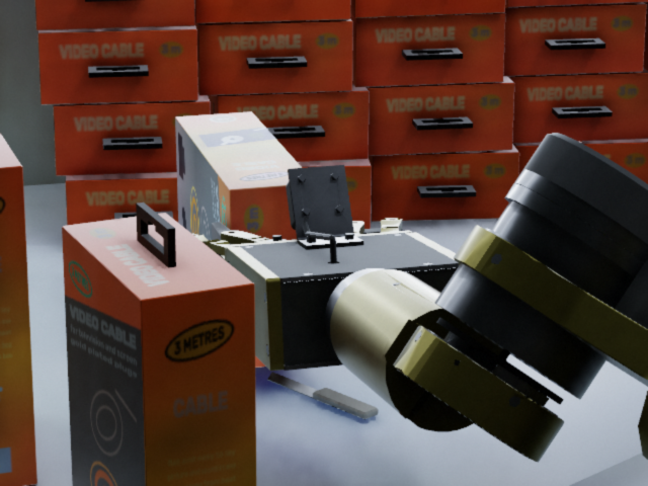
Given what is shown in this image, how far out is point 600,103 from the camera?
1378 millimetres

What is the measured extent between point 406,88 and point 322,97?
5.7cm

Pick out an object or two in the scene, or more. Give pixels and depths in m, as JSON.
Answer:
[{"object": "standing box", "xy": [139, 291], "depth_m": 0.774}, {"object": "small blade", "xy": [338, 402], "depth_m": 1.067}]

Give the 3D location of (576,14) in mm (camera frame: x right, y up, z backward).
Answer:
(166, 150, -1353)

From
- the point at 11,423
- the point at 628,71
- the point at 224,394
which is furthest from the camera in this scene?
the point at 628,71

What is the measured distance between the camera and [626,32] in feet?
4.47

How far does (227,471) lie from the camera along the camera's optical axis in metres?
0.80

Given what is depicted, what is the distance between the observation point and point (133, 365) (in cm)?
78.3

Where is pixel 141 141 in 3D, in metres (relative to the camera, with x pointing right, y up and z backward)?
(-0.115, 0.064, -1.299)

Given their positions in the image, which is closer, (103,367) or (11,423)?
(103,367)

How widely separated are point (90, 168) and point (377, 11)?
20.8cm

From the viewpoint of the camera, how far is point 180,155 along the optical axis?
46.75 inches

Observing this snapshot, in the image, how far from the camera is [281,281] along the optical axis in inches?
34.24

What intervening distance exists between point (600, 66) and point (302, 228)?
1.544 feet

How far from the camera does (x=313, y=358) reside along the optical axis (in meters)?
0.88

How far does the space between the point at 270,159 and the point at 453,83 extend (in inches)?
10.58

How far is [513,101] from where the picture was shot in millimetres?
1354

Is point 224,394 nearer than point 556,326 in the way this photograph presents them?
No
